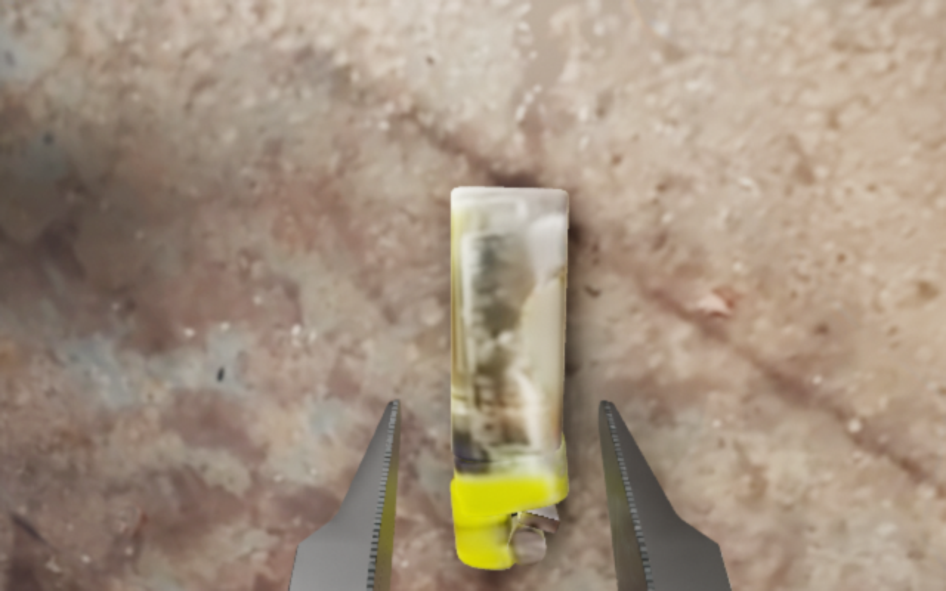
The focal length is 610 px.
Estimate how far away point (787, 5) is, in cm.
12.9
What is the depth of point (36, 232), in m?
0.138
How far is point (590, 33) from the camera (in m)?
0.130
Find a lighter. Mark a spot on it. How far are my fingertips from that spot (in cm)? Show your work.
Where the fingertips would meet: pixel (499, 403), depth ≈ 13.1 cm
Lighter: pixel (506, 282), depth ≈ 12.5 cm
Ahead = object depth - fingertip depth = 12.5 - 13.1 = -0.6 cm
Right of the fingertips ≈ 0.1 cm
Down from the fingertips ≈ -2.6 cm
Distance = √(ahead² + right² + down²) = √((-0.6)² + 0.1² + (-2.6)²) = 2.7 cm
